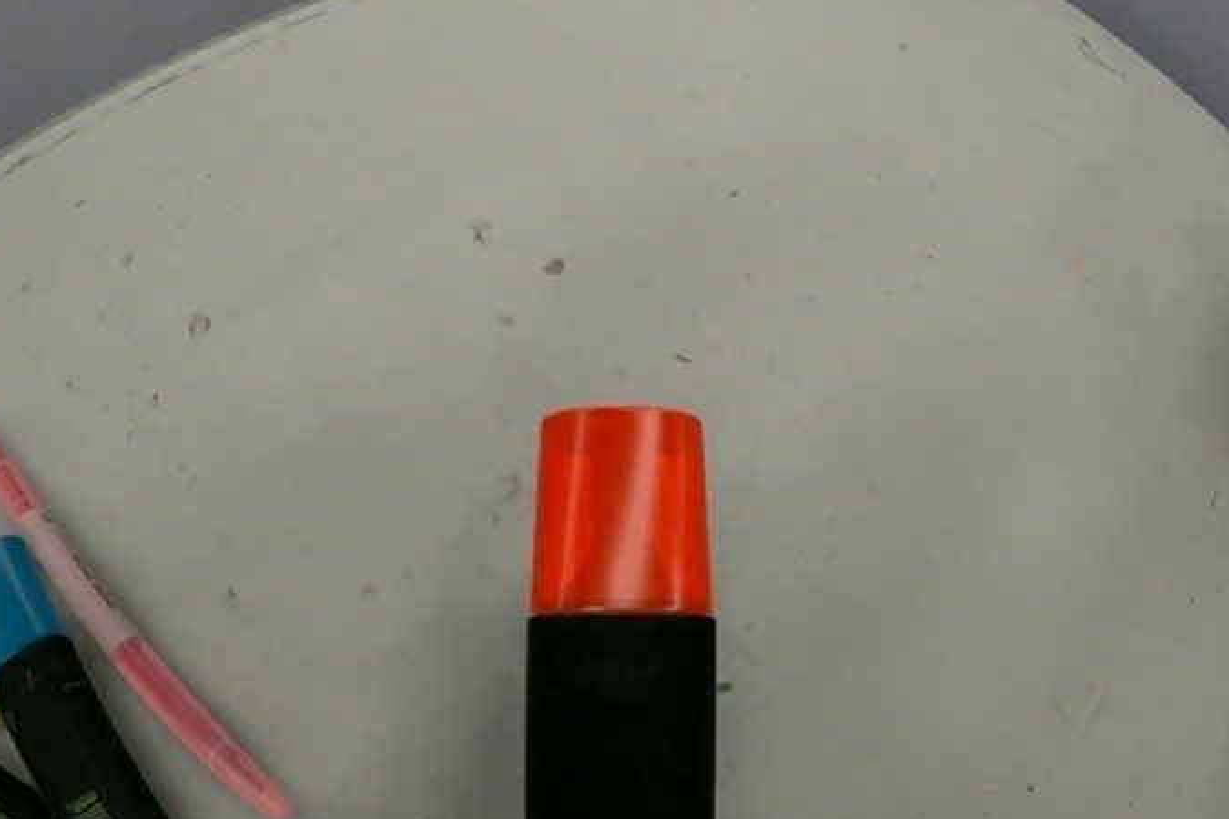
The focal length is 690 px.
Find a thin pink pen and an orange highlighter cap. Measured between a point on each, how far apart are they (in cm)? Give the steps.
Thin pink pen: at (110, 630), depth ≈ 12.5 cm
Orange highlighter cap: at (607, 548), depth ≈ 9.4 cm
Gap in the image plane ≈ 11.8 cm
Depth gap = 12.5 − 9.4 = 3.1 cm
Distance = √(gap in the image plane² + depth gap²) = √(11.8² + 3.1²) = 12.2 cm
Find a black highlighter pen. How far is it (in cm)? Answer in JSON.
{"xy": [621, 692], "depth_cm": 8.4}
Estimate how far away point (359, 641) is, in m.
0.14
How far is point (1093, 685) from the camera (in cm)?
14.5
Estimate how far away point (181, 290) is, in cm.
19.0
